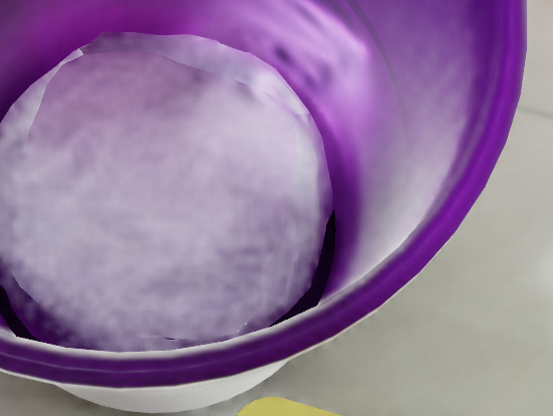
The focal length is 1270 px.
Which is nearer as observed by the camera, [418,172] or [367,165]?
[418,172]

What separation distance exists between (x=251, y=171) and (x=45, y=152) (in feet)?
0.299

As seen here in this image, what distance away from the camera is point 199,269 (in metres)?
0.542

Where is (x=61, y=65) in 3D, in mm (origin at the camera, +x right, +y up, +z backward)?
(-97, 64, -570)

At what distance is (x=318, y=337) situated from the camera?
0.352 m

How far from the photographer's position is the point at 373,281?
35.7cm

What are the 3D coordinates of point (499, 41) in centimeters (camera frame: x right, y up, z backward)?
(6.7, 5.0, -38.1)

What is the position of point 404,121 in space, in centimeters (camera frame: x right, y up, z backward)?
(5.2, 3.5, -51.4)

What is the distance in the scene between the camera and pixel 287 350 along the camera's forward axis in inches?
13.79

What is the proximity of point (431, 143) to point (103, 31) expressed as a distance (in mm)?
222

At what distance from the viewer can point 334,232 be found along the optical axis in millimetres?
637

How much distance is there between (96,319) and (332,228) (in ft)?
0.477

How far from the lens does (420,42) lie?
478 mm

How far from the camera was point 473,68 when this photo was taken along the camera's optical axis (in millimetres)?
409

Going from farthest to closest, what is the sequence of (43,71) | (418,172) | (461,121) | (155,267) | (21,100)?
(43,71) → (21,100) → (155,267) → (418,172) → (461,121)

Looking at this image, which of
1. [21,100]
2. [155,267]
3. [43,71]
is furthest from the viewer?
[43,71]

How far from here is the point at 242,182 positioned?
552mm

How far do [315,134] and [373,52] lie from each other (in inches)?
2.61

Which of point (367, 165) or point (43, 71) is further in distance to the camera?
point (43, 71)

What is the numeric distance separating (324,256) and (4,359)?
1.003 feet

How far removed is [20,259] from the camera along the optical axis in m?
0.548
